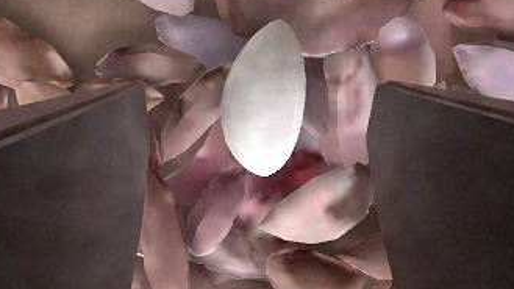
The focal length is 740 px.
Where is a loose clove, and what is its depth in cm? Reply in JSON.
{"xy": [266, 77], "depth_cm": 10.2}
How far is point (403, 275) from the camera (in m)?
0.085
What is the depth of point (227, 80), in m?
0.105
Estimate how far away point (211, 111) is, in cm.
11.1
